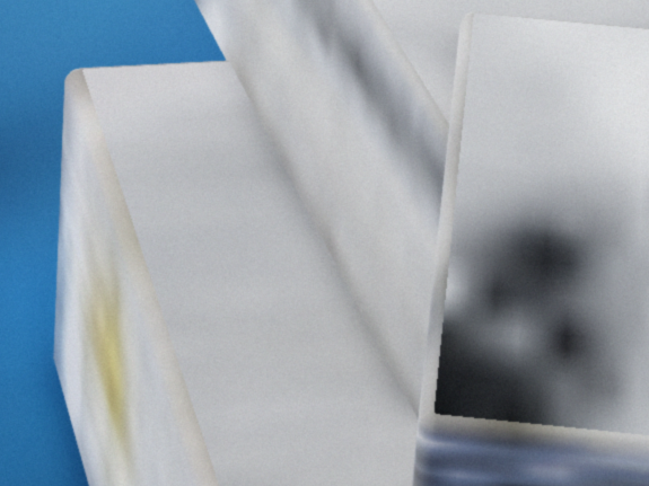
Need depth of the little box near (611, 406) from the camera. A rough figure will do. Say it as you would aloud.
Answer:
Thirty-three centimetres.
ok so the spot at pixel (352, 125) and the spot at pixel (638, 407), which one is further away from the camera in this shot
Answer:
The spot at pixel (352, 125).
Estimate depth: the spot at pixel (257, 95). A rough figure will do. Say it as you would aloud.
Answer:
Forty-seven centimetres.
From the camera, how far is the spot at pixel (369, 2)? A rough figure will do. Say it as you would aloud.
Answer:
Forty-two centimetres.
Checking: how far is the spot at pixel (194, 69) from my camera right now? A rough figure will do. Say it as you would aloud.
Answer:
Forty-eight centimetres.
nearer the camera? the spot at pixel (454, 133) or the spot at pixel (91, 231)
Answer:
The spot at pixel (454, 133).
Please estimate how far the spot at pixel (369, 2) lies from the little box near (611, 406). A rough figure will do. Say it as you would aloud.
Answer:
Ten centimetres.
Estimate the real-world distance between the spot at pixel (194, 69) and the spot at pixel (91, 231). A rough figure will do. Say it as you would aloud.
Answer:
Three centimetres.
